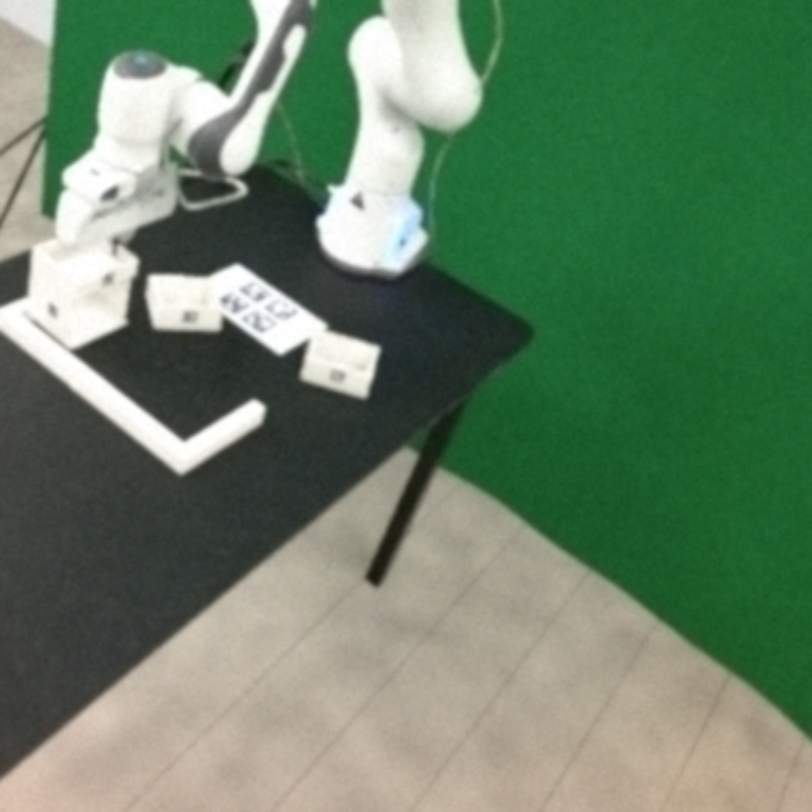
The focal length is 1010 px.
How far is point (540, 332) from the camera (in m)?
2.279
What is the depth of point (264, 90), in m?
1.316
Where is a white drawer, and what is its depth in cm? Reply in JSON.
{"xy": [336, 366], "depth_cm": 155.6}
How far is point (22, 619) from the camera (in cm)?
114.1
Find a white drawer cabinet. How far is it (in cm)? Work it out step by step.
Location: (96, 300)
Endpoints: (29, 289), (127, 298)
Apparent size = sqrt((127 - 29)**2 + (298 - 289)**2) = 98 px
Real size ~ 14.4 cm
Depth = focal length * real size / apparent size = 1010 * 14.4 / 98 = 148.4 cm
